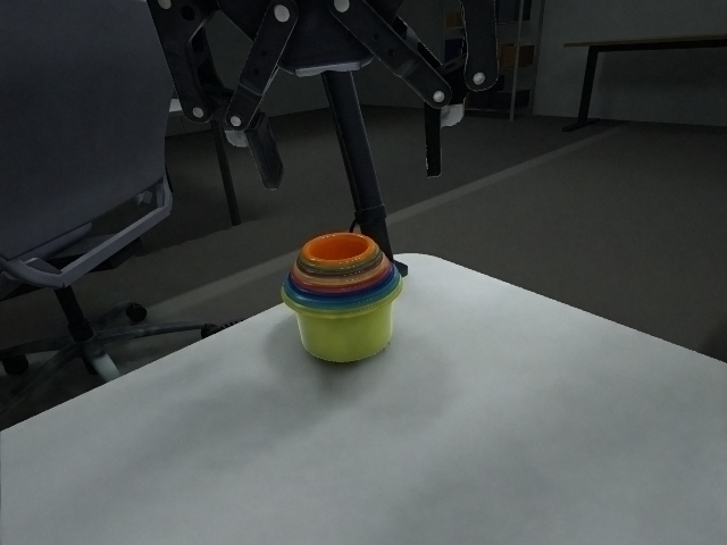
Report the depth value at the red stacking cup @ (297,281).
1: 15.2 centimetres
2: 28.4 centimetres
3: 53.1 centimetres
2: 28.4 centimetres

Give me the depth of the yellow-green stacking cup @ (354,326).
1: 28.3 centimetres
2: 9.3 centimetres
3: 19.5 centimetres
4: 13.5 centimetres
1: 28.3 centimetres

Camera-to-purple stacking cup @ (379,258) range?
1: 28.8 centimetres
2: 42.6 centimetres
1: 28.8 centimetres

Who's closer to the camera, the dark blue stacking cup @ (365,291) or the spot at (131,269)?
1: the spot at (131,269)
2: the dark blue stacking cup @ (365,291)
2: the dark blue stacking cup @ (365,291)

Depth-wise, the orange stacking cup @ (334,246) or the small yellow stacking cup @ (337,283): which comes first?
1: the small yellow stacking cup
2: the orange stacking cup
1: the small yellow stacking cup

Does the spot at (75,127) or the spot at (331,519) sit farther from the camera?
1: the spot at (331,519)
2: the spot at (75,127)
2: the spot at (75,127)

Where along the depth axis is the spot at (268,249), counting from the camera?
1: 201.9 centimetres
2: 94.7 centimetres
1: 201.9 centimetres

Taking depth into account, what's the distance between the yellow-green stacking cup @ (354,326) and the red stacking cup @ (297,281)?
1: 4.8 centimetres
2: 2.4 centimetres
1: 4.8 centimetres

